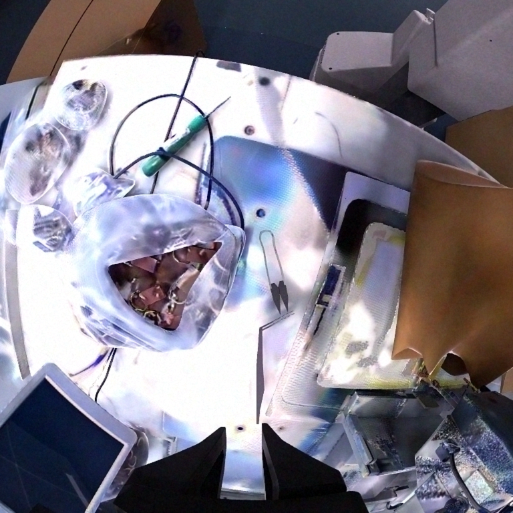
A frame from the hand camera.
Operator: How far left or right should I steer the arm to line up with the point at <292, 350>? (in centimeters)
Robot: 5.1 right
Operator: Is the separation between the point at <198, 332> and the tool tip below 6 centimeters? Answer yes or no.
Robot: No.
Operator: How far ahead along the tool axis is the point at <292, 350> from the TCP? (in centimeters)
Robot: 17.5
Operator: Distance from the jaw tips to the point at <98, 296> along the approach axis? (in centimeters)
Robot: 10.5
